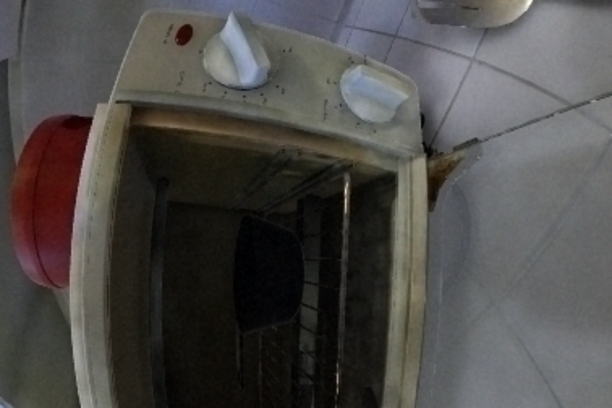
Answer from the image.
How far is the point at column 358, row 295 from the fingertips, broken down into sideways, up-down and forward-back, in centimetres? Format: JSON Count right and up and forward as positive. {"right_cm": 1.8, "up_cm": 5.7, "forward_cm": 5.1}
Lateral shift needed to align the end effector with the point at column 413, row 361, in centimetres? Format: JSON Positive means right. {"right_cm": 4.5}
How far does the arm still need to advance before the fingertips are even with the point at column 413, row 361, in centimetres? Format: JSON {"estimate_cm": 0.5}
